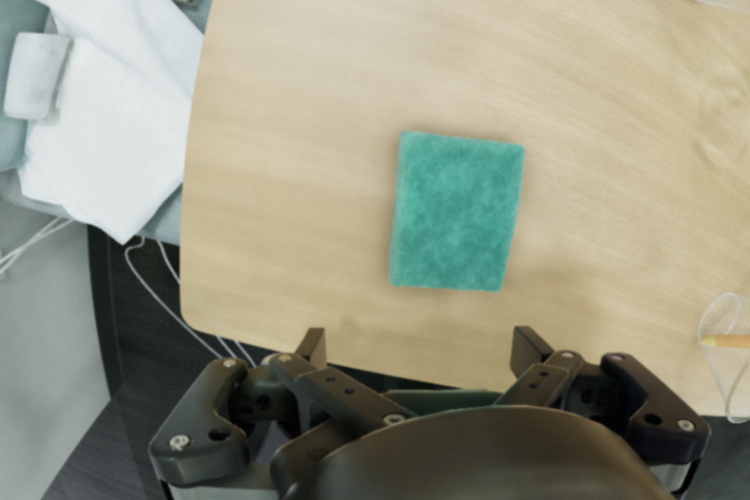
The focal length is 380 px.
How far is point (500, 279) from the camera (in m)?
0.201
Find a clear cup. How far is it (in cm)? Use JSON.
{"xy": [733, 316], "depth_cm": 19.7}
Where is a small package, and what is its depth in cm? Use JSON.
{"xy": [47, 55], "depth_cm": 31.0}
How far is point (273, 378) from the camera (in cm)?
12.1
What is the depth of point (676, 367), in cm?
25.8
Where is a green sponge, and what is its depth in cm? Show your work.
Location: (451, 176)
Edges: (393, 207), (516, 218)
Size in the image = √((516 − 393)² + (218 − 207)²) = 123 px
Actual size ≈ 6.2 cm
Depth = focal length × actual size ÷ size in the image = 380 × 6.2 ÷ 123 = 19.2 cm
